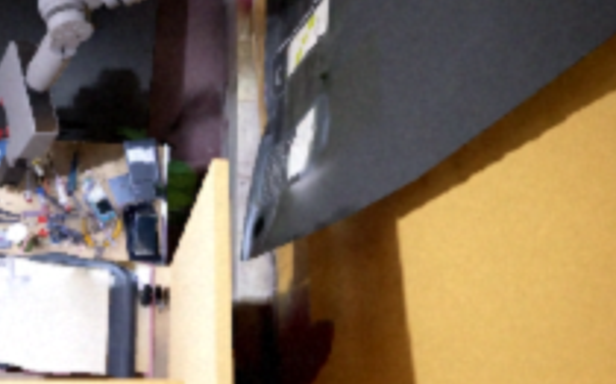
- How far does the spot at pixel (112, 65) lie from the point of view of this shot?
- approx. 156.7cm
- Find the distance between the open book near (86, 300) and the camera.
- approx. 90.2cm
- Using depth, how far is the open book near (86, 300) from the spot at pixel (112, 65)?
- approx. 88.8cm
